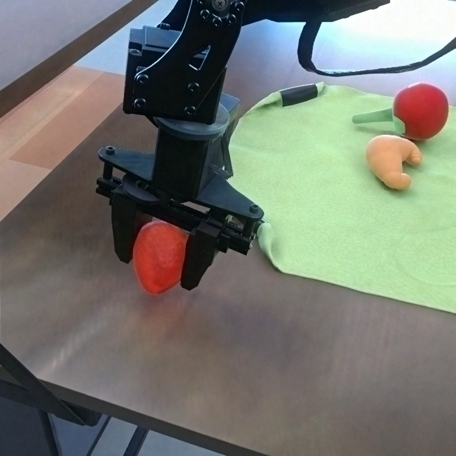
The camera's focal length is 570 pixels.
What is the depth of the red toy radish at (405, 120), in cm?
53.2
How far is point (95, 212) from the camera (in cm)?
43.2
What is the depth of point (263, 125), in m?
0.54
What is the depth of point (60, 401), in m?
0.32
